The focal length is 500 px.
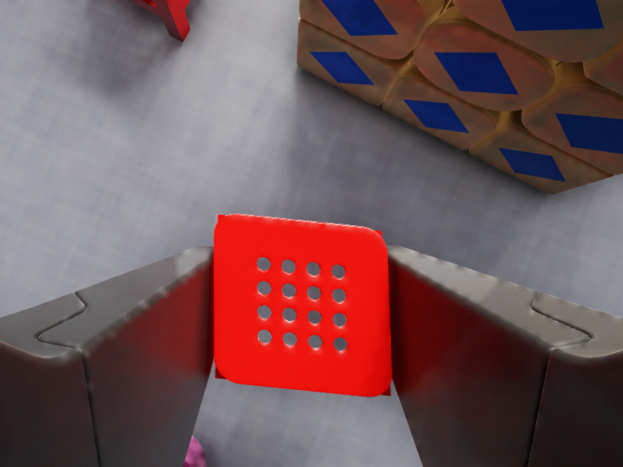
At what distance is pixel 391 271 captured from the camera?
3.13 inches

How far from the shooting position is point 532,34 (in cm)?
9.0

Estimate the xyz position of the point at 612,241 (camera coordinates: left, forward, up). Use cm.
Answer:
(-8.9, 15.3, -0.2)

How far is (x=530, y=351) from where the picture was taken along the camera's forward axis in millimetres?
45

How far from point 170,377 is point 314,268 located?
3.50 inches

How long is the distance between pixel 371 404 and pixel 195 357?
8.8cm

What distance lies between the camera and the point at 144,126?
149 millimetres

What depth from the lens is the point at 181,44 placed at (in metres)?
0.152

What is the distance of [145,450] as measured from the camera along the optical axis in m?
0.054

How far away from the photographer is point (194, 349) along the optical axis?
0.071 meters

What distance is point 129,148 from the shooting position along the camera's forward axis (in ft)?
0.486

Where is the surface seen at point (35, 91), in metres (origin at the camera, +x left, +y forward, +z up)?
(0.084, 0.148, 0.043)

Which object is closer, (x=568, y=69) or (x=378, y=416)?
(x=568, y=69)

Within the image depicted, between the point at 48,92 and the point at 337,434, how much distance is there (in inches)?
5.27

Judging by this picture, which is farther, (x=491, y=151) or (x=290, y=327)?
(x=491, y=151)

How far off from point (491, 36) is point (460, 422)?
2.82 inches

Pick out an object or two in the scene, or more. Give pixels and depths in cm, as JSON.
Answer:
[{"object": "red toy stool", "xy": [242, 278], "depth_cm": 7.6}]

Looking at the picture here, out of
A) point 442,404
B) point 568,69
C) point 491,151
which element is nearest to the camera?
point 442,404
